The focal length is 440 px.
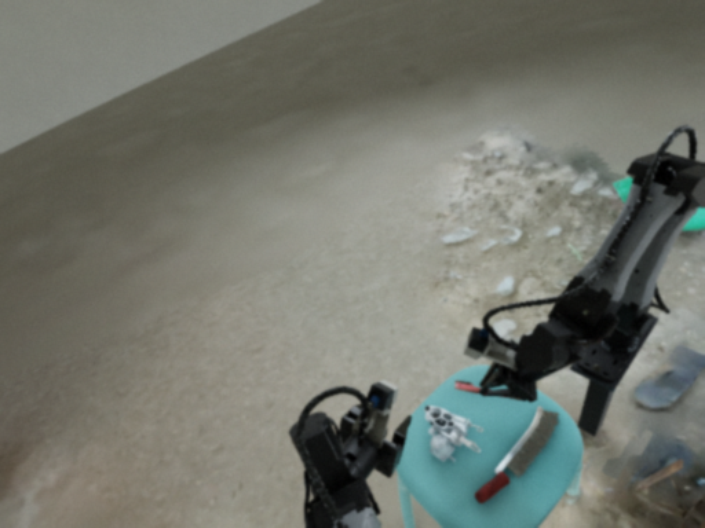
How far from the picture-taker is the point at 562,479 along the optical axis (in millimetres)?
753

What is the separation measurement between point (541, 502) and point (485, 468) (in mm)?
101

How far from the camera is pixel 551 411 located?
827mm

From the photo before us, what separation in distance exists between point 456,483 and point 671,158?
2.096ft

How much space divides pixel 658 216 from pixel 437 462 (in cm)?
55.3

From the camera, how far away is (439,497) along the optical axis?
77.7 cm

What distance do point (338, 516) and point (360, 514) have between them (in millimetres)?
34

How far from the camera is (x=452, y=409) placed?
88.4 cm

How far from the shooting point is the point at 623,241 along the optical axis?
0.661 meters

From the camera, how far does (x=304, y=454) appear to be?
1.686ft

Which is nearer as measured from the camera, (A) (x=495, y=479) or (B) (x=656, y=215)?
(B) (x=656, y=215)

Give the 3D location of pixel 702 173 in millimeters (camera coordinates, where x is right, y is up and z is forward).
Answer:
(490, 126, 618)

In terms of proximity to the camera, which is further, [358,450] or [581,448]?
[581,448]

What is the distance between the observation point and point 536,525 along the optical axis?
723 mm

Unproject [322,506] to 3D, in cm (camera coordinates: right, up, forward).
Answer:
(-3.6, -29.5, 53.8)

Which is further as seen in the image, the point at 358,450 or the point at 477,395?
the point at 477,395

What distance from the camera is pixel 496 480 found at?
2.489ft
